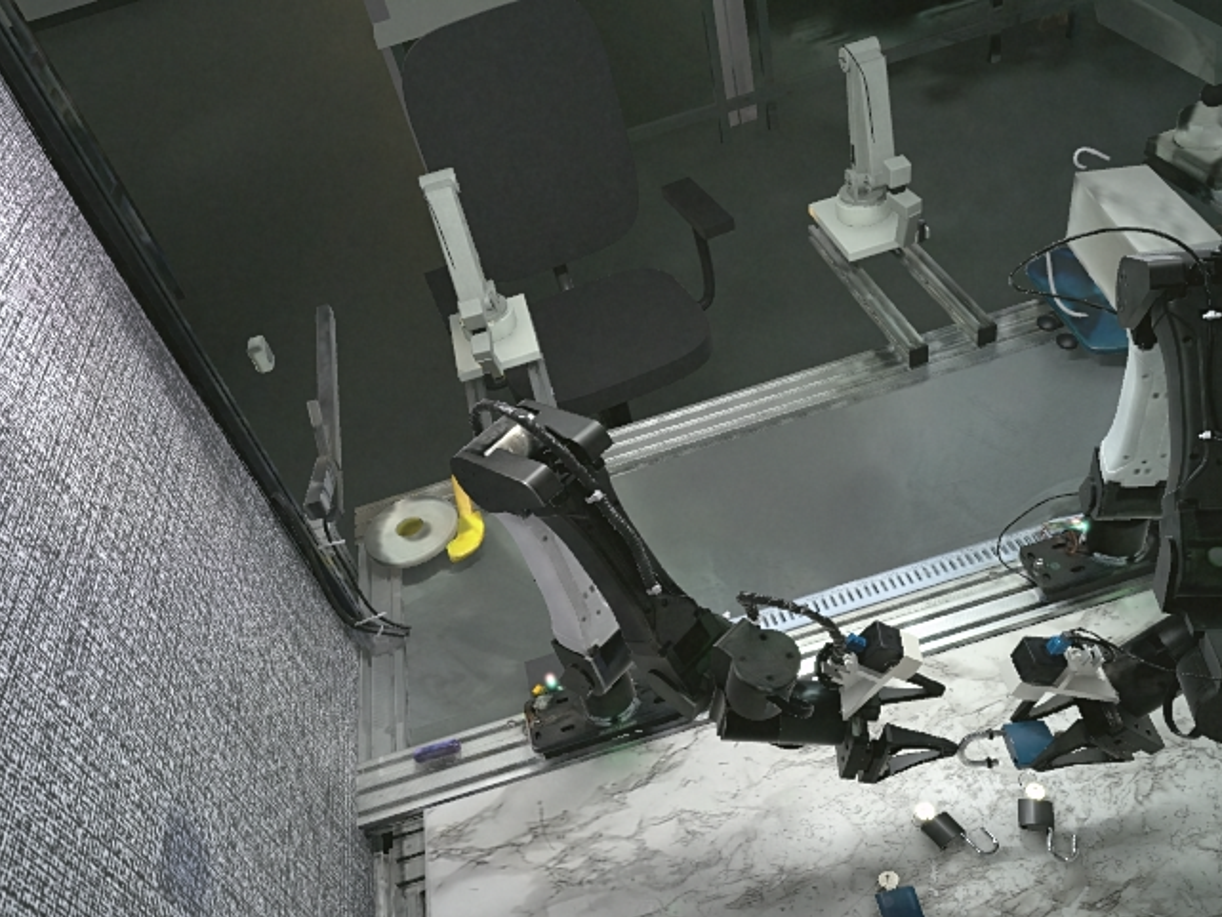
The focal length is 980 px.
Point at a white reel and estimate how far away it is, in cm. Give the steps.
Pixel: (410, 540)
Edges: (368, 553), (455, 509)
Span in pixels = √((455 - 368)² + (553 - 509)²) = 97 px
Actual span ≈ 13.9 cm
Distance = focal length · actual span / span in pixels = 980 · 13.9 / 97 = 140.4 cm
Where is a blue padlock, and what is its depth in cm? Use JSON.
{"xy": [1017, 738], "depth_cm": 89.6}
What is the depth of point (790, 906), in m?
0.950
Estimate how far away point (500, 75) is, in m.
2.127
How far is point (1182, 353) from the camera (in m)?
0.769
